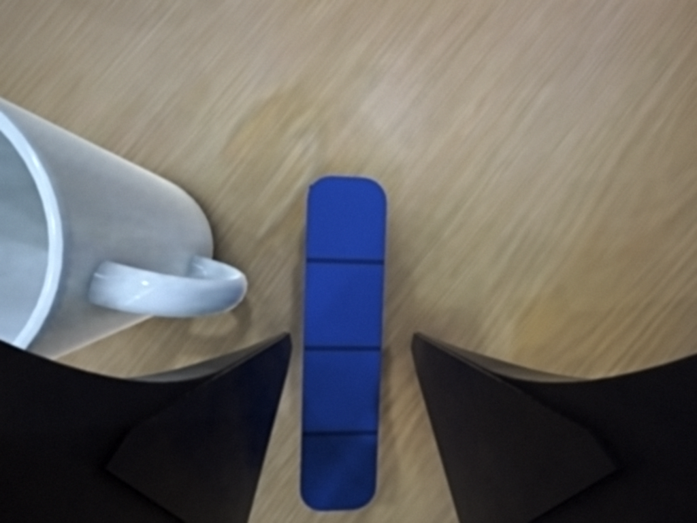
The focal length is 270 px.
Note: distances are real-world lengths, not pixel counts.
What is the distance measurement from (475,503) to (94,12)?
26.3 cm

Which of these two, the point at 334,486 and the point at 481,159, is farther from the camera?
the point at 481,159

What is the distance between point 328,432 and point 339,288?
53 millimetres

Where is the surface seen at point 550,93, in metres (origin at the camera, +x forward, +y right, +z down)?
(0.158, 0.120, -0.100)

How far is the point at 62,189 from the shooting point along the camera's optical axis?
0.062 meters

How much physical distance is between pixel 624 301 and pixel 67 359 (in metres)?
0.329

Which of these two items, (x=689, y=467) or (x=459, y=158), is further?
(x=459, y=158)

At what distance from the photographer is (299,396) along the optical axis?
0.155 metres

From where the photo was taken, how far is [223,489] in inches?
2.55

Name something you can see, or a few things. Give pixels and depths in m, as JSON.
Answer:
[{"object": "blue building block", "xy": [335, 390], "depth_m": 0.098}]

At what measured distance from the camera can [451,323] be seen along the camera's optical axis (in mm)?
160

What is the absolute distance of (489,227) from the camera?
15.9 centimetres

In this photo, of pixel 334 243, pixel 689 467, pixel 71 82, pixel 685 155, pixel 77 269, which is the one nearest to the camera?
pixel 689 467

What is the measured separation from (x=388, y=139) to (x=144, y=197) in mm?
121

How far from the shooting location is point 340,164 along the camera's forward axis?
15.1 centimetres

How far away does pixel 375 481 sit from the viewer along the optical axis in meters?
0.100

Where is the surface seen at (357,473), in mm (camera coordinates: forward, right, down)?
(100, 3, 79)

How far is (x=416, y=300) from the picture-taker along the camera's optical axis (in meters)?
0.158
